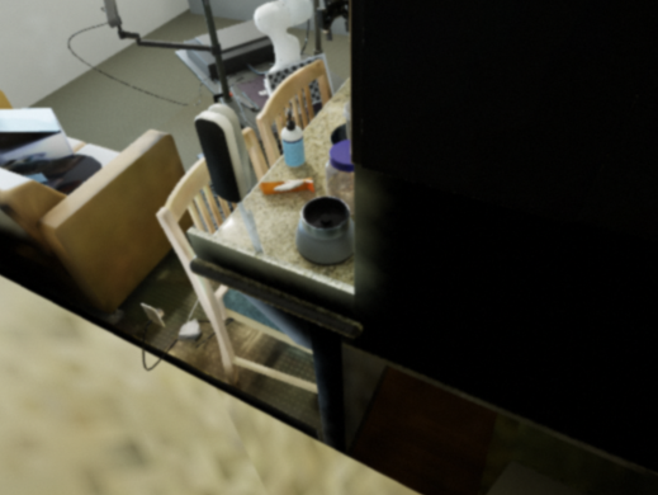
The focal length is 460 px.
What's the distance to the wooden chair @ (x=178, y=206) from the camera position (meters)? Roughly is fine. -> about 1.3 m
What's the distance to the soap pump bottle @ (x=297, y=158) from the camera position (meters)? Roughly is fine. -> about 1.4 m
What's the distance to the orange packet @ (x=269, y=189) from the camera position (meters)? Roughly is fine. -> about 1.4 m
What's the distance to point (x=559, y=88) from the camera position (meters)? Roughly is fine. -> about 0.5 m
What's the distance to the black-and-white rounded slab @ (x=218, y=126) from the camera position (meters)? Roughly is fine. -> about 0.8 m
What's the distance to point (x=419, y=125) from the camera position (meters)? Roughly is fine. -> about 0.6 m
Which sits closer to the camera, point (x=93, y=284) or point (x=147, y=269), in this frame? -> point (x=93, y=284)
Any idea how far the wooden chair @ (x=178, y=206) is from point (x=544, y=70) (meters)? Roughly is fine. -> about 1.0 m
